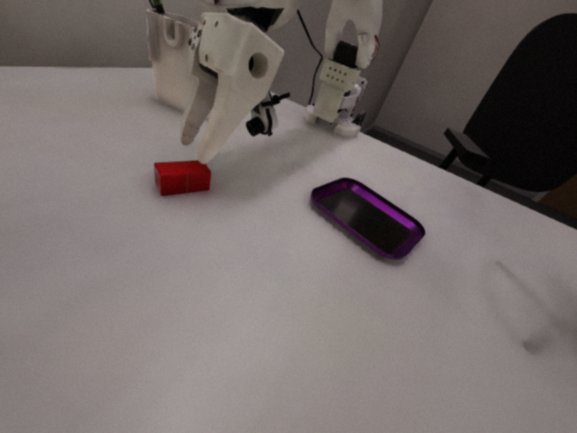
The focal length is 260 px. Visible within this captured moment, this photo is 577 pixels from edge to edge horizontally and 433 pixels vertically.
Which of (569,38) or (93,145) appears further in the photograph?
(569,38)

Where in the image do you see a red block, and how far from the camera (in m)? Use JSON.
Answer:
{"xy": [164, 173], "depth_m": 0.198}

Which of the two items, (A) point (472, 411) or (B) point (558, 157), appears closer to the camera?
(A) point (472, 411)

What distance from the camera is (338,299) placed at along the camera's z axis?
0.176 m

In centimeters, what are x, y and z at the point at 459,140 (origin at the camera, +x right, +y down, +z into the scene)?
(56.3, -25.1, 84.4)

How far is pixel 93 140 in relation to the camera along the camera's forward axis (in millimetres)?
241

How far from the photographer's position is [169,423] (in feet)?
0.342

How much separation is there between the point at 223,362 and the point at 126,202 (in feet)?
0.451

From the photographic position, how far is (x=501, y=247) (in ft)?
0.976

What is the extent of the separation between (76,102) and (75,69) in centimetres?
12.5

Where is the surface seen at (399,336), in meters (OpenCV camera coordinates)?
(0.072, 0.078, 0.166)

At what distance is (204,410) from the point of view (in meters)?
0.110

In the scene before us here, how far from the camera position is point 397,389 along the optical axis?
0.140 m

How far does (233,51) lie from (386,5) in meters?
1.853

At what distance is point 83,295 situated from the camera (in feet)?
0.437

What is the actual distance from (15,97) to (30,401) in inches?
12.17

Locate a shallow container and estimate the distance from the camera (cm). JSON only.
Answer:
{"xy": [363, 219], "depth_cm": 26.0}

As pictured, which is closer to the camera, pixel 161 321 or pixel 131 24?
pixel 161 321

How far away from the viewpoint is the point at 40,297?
0.416ft
